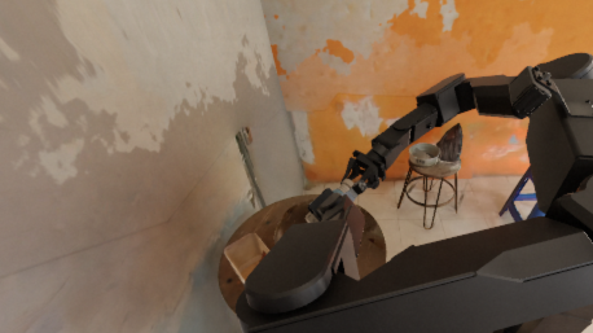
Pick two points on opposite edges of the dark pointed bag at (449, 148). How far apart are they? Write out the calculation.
True size ≈ 20.3 cm
Endpoints: (449, 129), (449, 161)
Size in pixels = 161 - 129 = 32 px
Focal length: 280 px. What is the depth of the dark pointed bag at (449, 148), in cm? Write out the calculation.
Depth = focal length · true size / size in pixels = 280 · 20.3 / 32 = 177.6 cm
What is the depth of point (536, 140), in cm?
48.8
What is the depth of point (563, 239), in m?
0.262
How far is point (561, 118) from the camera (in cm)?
40.1
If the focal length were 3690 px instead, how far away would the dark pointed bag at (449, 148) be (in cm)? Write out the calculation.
Depth = focal length · true size / size in pixels = 3690 · 20.3 / 32 = 2340.8 cm
